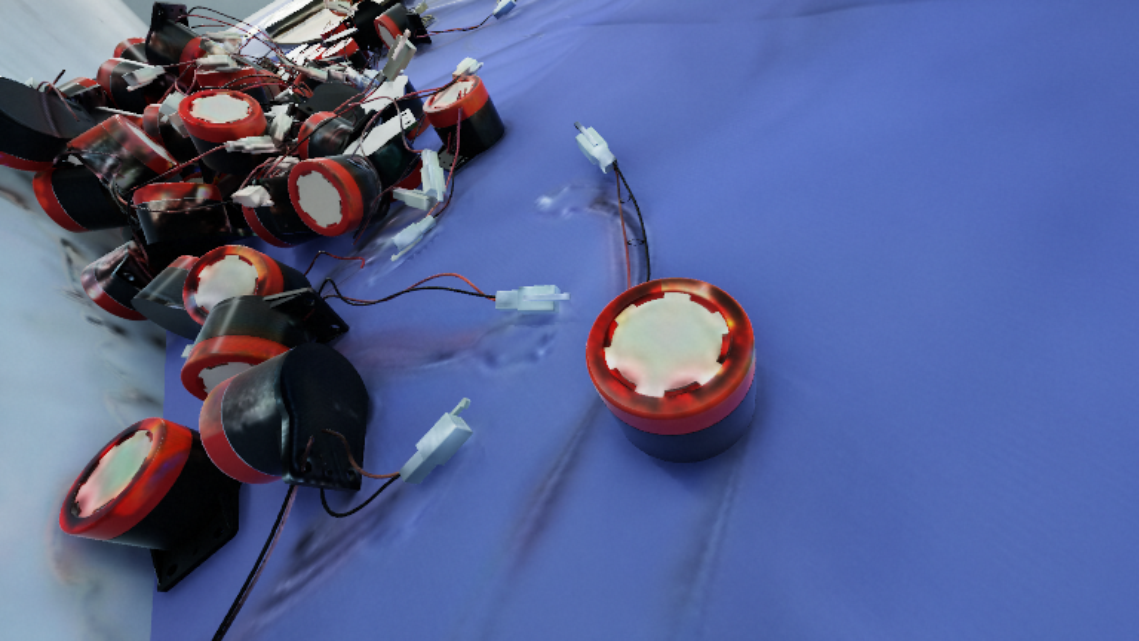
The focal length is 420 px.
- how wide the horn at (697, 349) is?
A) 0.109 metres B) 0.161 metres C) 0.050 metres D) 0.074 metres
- C
